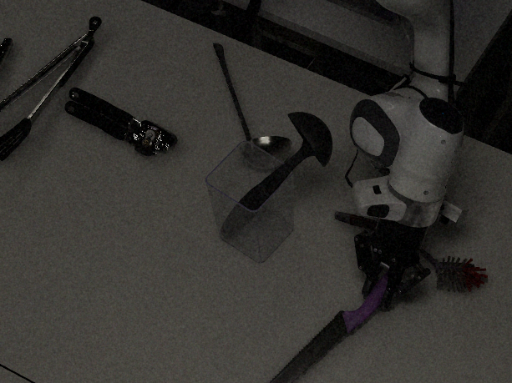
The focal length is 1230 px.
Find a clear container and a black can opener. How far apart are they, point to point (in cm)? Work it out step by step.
Clear container: at (246, 158), depth ≈ 198.5 cm
Black can opener: at (143, 130), depth ≈ 213.3 cm
Difference across the image ≈ 19.7 cm
Depth difference = 213.3 - 198.5 = 14.8 cm
Distance = sqrt(difference across the image^2 + depth difference^2) = sqrt(19.7^2 + 14.8^2) = 24.6 cm
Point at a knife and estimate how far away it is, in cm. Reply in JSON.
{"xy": [332, 336], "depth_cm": 192.4}
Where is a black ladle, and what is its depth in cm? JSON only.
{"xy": [315, 131], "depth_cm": 181.0}
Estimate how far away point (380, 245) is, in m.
1.898
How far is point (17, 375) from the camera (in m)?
1.929
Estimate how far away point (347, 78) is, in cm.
252.4
